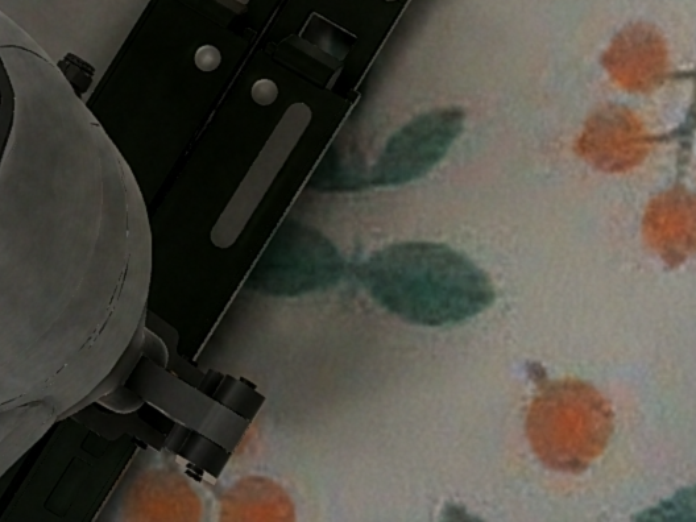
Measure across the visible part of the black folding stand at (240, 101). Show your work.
True span ~ 6.4 cm
Endpoints: (129, 32), (324, 154)
Span in pixels = sqrt((324 - 129)**2 + (154 - 32)**2) = 230 px
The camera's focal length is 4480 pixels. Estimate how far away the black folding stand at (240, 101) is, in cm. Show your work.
Distance from the camera = focal length * true span / span in pixels = 4480 * 6.4 / 230 = 124.7 cm
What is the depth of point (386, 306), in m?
1.249
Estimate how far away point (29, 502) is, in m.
1.227
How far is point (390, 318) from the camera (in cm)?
124.8
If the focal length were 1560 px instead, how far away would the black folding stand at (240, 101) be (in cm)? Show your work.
Distance from the camera = focal length * true span / span in pixels = 1560 * 6.4 / 230 = 43.4 cm
